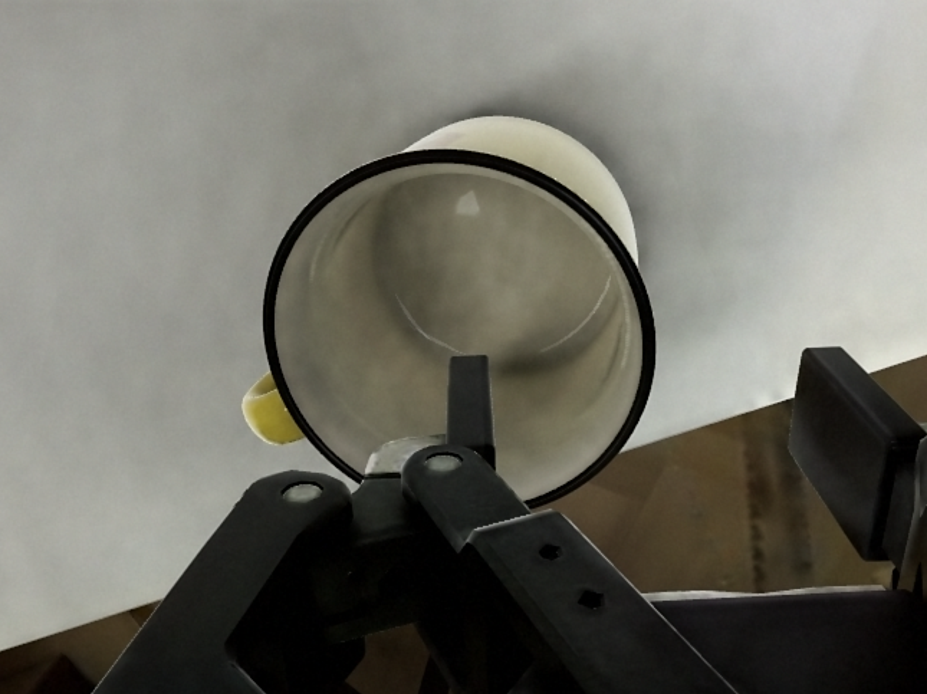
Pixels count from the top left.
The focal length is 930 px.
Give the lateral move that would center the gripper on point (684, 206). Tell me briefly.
3.5cm to the right, more or less.
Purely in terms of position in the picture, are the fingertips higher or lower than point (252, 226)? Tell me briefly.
In the picture, the fingertips appear lower than point (252, 226).
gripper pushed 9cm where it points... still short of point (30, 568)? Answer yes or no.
Yes.
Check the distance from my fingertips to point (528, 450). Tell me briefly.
8.3cm, roughly.
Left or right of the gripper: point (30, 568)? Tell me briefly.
From what I can see, left.
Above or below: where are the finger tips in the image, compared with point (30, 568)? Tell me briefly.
In the image, the finger tips are above point (30, 568).
